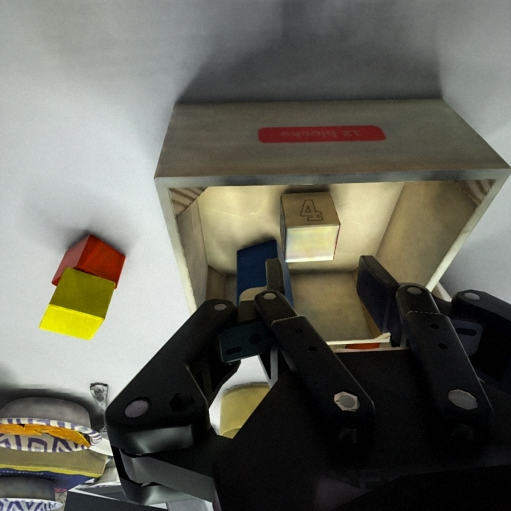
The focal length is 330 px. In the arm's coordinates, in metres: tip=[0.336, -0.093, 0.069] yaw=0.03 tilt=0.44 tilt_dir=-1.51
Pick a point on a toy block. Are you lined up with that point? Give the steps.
Toy block: pixel (301, 211)
Spot straight below the gripper: (312, 244)
Error right in the image ≈ -0.006 m
Error up in the image ≈ 0.013 m
Image right, in the arm's axes = (cos(yaw), sin(yaw)) = (cos(0.03), sin(0.03)) = (1.000, 0.030)
Image up, in the arm's axes = (-sin(yaw), cos(yaw)) = (-0.030, 1.000)
Move = error right × image right + error up × image up = -0.006 × (1.000, 0.030) + 0.013 × (-0.030, 1.000) = (-0.006, 0.013) m
Target = tip + move = (0.336, -0.093) + (-0.006, 0.013) = (0.330, -0.080) m
Length of the move = √((-0.006)² + 0.013²) = 0.014 m
Lined up (within 0.02 m)? 0.014 < 0.02, so yes
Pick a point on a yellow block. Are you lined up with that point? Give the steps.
Yellow block: pixel (78, 309)
Spot straight below the gripper: (312, 244)
Error right in the image ≈ -0.134 m
Error up in the image ≈ -0.023 m
Image right, in the arm's axes = (cos(yaw), sin(yaw)) = (cos(0.03), sin(0.03)) = (1.000, 0.030)
Image up, in the arm's axes = (-sin(yaw), cos(yaw)) = (-0.030, 1.000)
Move = error right × image right + error up × image up = -0.134 × (1.000, 0.030) + (-0.023) × (-0.030, 1.000) = (-0.133, -0.027) m
Target = tip + move = (0.336, -0.093) + (-0.133, -0.027) = (0.203, -0.120) m
Length of the move = √((-0.133)² + (-0.027)²) = 0.136 m
Lined up (within 0.02 m)? 0.136 ≥ 0.02, so no
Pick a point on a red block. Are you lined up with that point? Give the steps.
Red block: pixel (104, 261)
Spot straight below the gripper: (312, 244)
Error right in the image ≈ -0.131 m
Error up in the image ≈ -0.027 m
Image right, in the arm's axes = (cos(yaw), sin(yaw)) = (cos(0.03), sin(0.03)) = (1.000, 0.030)
Image up, in the arm's axes = (-sin(yaw), cos(yaw)) = (-0.030, 1.000)
Move = error right × image right + error up × image up = -0.131 × (1.000, 0.030) + (-0.027) × (-0.030, 1.000) = (-0.130, -0.031) m
Target = tip + move = (0.336, -0.093) + (-0.130, -0.031) = (0.206, -0.124) m
Length of the move = √((-0.130)² + (-0.031)²) = 0.134 m
Lined up (within 0.02 m)? 0.134 ≥ 0.02, so no
